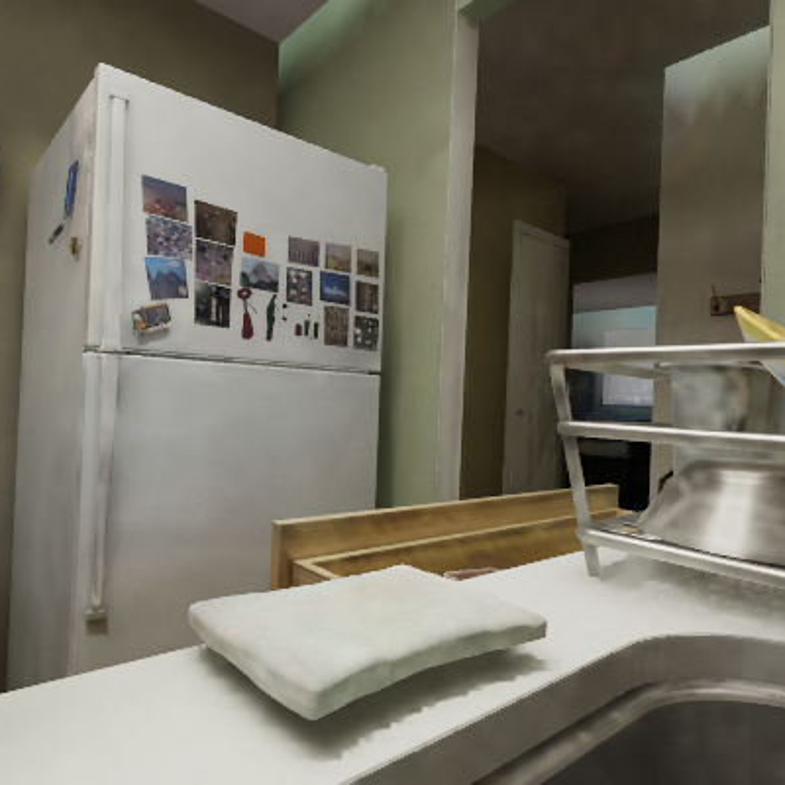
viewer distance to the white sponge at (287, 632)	17.2 centimetres
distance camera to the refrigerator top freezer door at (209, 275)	121.4 centimetres
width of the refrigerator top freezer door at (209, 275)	54.2 centimetres
